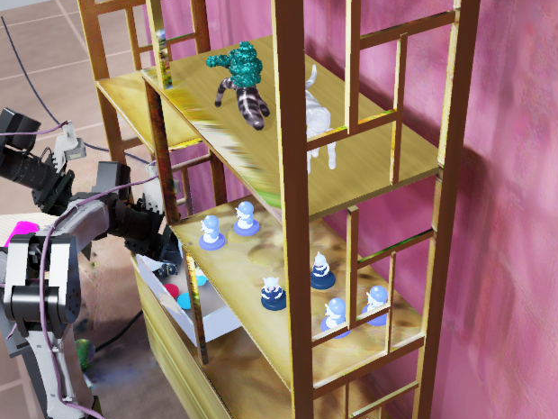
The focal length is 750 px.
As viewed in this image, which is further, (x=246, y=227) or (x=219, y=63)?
(x=246, y=227)

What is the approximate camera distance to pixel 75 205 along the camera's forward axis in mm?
1215

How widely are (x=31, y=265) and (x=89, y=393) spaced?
24.5 cm

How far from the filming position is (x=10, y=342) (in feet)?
5.108

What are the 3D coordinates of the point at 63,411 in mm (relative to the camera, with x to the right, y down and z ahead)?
(-339, 317, 1193)

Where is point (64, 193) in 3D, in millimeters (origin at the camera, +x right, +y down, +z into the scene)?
(-427, -32, 1505)

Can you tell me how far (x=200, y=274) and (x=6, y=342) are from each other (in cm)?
41.9

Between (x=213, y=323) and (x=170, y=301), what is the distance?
10.3cm

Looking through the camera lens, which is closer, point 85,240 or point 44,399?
point 85,240

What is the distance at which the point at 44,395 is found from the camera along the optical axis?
69.00 inches

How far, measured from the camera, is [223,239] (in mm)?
1307

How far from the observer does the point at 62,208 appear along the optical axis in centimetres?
152.4

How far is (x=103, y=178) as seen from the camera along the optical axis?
1.361 metres

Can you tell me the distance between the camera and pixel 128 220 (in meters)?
1.386

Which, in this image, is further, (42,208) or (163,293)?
(163,293)

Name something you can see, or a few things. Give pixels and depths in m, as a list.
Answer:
- teal figurine (241, 73): 0.979 m

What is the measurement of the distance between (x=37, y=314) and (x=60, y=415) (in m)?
0.215

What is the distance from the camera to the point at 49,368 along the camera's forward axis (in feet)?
3.747
